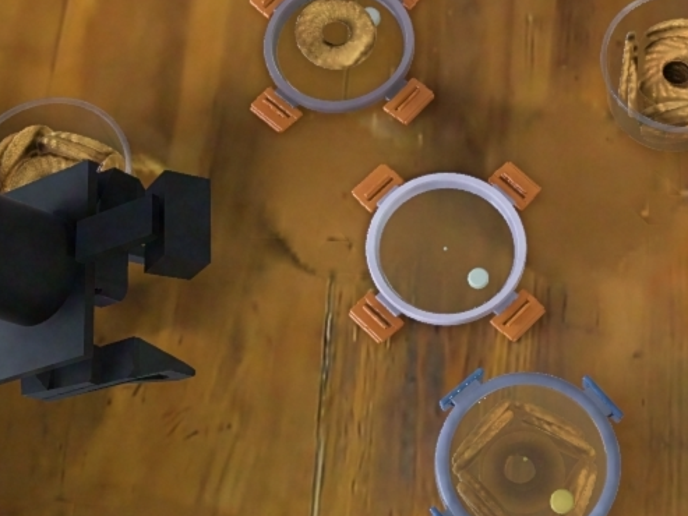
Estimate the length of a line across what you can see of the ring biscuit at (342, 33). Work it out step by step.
Actual span ~ 6.3 cm
Edge pixels: (296, 33), (376, 33)
Span in pixels = 376 - 296 = 80 px
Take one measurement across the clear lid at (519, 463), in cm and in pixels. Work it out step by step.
Actual span ~ 11.8 cm
Edge pixels: (435, 458), (620, 471)
Span in pixels = sqrt((620 - 435)**2 + (471 - 458)**2) = 185 px
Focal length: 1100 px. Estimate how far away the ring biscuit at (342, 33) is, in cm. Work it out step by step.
Distance from the camera = focal length * actual span / span in pixels = 1100 * 6.3 / 80 = 86.6 cm
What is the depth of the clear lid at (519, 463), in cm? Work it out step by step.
Distance from the camera = focal length * actual span / span in pixels = 1100 * 11.8 / 185 = 70.2 cm
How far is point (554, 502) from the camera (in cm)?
69.2
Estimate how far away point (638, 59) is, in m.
0.820
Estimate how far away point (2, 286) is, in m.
0.500
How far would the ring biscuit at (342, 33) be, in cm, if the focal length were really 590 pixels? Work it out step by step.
Distance from the camera = focal length * actual span / span in pixels = 590 * 6.3 / 80 = 46.5 cm
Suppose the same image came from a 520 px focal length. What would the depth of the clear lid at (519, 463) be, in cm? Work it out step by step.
Distance from the camera = focal length * actual span / span in pixels = 520 * 11.8 / 185 = 33.2 cm
